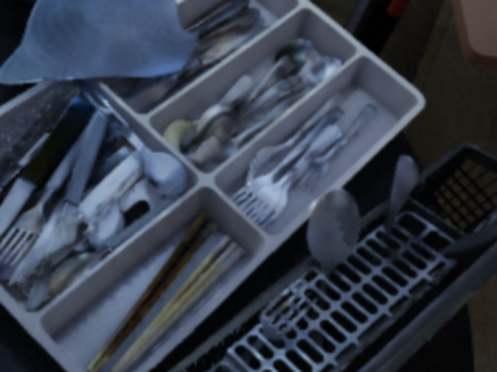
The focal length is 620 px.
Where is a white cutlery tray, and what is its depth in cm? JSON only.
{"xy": [131, 270], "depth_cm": 60.1}
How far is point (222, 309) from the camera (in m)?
0.606
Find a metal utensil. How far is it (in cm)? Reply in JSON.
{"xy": [405, 180], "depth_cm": 44.6}
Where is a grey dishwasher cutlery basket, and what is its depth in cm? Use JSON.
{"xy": [349, 309], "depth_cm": 55.5}
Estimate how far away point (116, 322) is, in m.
0.577
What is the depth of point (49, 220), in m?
0.580
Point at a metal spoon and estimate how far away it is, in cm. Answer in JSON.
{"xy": [326, 224], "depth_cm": 46.8}
